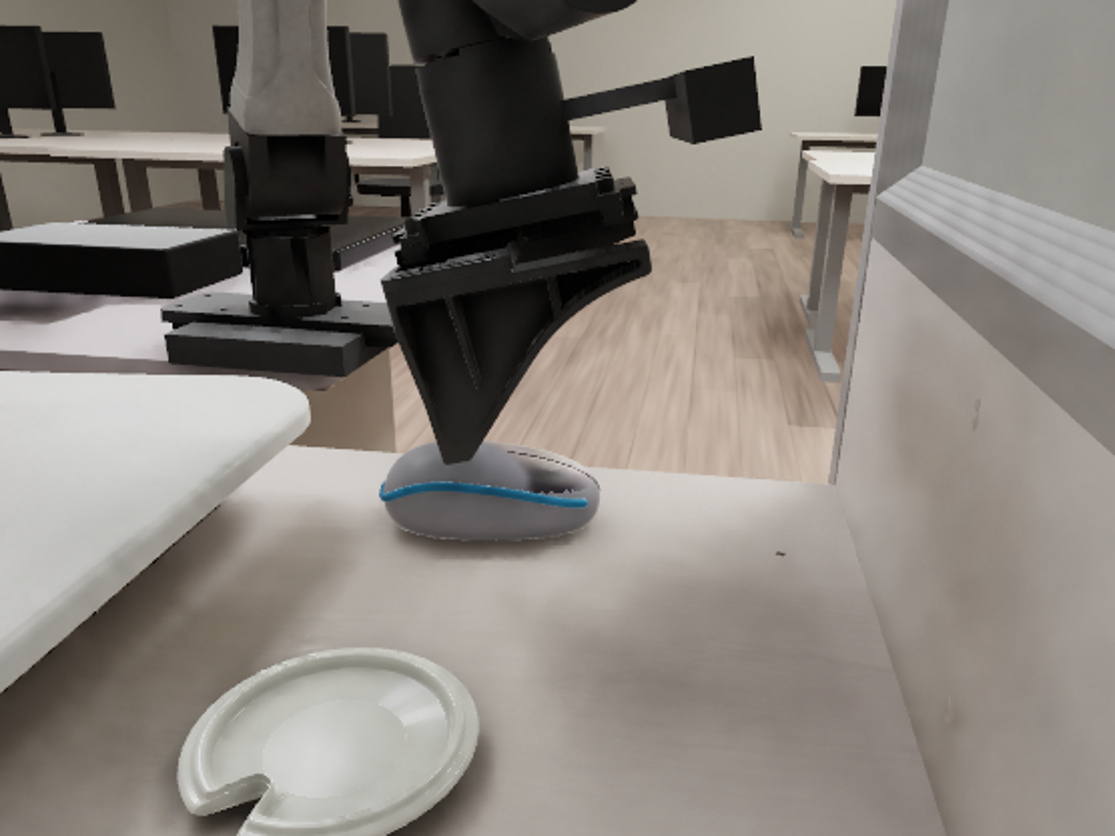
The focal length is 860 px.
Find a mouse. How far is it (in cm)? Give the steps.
Position in the image: (514, 496)
Edges: (379, 490), (599, 490)
Span in the image = 599 − 379 = 220 px
Physical span ≈ 10.5 cm
Depth = focal length × physical span ÷ span in the image = 860 × 10.5 ÷ 220 = 41.0 cm
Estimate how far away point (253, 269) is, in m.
0.652
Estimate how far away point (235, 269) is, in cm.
95.0
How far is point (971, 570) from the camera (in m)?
0.244
